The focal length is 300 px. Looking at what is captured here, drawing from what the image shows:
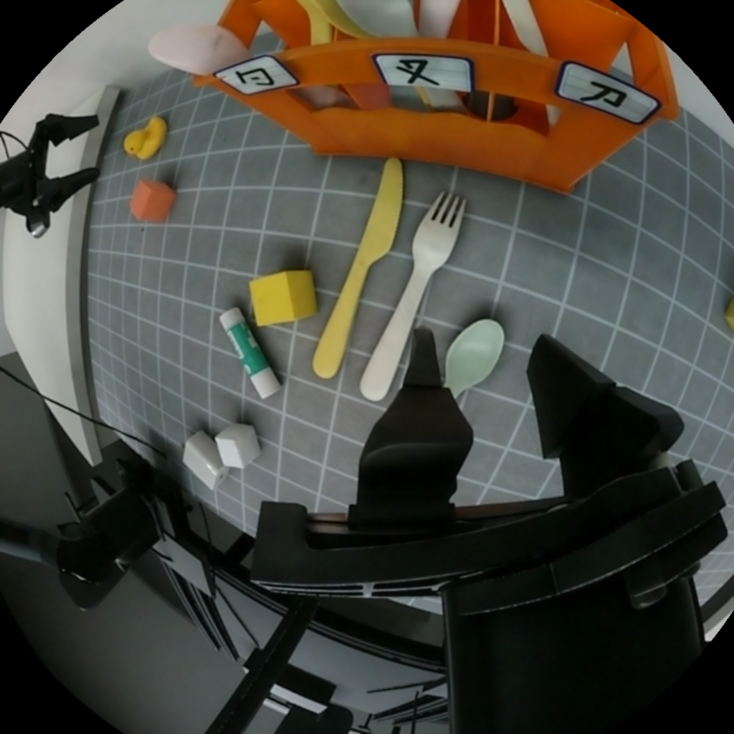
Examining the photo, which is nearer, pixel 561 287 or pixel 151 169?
pixel 561 287

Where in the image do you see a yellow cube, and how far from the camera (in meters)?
(291,297), 0.196 meters

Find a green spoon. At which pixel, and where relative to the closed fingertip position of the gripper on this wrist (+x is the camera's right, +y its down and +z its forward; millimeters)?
(482, 335), offset (28, -11, 68)

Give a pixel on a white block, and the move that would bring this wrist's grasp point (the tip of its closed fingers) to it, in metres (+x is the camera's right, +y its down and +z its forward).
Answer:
(213,469), offset (-0.213, 0.120, 0.161)

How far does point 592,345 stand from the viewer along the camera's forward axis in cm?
17.5

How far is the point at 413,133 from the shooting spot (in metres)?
0.132

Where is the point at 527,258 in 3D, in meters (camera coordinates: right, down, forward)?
(0.108, -0.073, 0.175)

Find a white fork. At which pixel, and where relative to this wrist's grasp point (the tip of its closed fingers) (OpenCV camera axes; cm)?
(434, 247), offset (-0.6, -6.6, 5.7)

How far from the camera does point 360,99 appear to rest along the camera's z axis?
4.23 inches

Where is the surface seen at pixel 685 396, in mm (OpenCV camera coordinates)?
(267, 25, 152)

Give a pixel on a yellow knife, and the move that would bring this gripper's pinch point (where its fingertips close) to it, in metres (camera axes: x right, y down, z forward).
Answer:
(335,328), offset (-0.072, -0.018, 0.098)

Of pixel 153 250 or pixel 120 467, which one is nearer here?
pixel 153 250

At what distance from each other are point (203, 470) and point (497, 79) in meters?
0.388

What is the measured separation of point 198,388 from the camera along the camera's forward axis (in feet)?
0.974

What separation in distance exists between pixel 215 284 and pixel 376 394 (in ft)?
0.594

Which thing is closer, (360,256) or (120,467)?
(360,256)

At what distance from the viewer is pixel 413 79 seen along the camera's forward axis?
0.076 metres

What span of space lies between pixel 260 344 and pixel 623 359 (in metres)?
0.297

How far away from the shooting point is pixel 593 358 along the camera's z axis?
17.7 centimetres

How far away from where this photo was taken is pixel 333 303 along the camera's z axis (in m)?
0.225

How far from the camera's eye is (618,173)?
0.436 ft

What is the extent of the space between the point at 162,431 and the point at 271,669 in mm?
335
